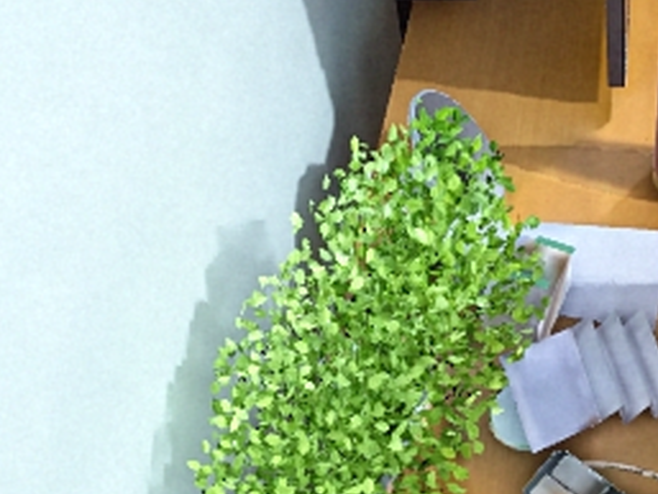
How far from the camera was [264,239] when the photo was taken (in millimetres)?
719

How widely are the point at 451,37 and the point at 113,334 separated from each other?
47.6cm

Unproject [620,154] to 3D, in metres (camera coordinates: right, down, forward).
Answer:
(0.238, -0.075, 0.708)

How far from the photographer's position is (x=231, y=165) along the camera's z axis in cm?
63.7

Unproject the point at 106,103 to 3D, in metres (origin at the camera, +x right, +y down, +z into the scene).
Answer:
(-0.122, -0.078, 0.462)

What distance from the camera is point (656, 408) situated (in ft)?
1.921

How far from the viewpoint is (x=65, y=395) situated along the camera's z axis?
44.8cm

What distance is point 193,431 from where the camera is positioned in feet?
2.006

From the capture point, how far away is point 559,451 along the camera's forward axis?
1.846ft

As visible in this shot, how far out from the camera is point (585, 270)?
2.147 ft

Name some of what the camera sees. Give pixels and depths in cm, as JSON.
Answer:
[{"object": "green plant", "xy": [344, 469], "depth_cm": 46.2}]

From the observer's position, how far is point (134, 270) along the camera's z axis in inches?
20.01
